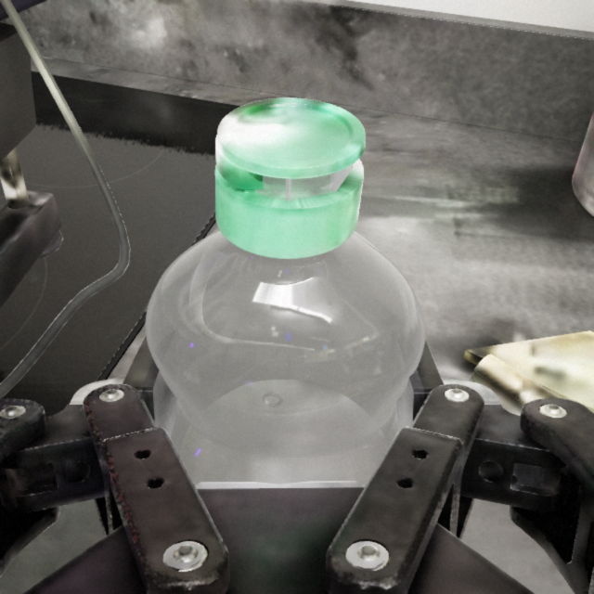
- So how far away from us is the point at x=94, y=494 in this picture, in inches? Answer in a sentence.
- The point at x=94, y=494 appears at a camera distance of 5.9 inches.
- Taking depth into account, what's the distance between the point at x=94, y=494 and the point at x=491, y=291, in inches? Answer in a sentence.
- From the point at x=94, y=494 to the point at x=491, y=291 it is 16.4 inches.
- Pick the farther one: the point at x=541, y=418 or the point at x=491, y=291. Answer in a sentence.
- As for the point at x=541, y=418 and the point at x=491, y=291, the farther away is the point at x=491, y=291.
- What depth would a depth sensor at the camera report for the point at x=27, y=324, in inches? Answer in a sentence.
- The point at x=27, y=324 appears at a camera distance of 18.6 inches.
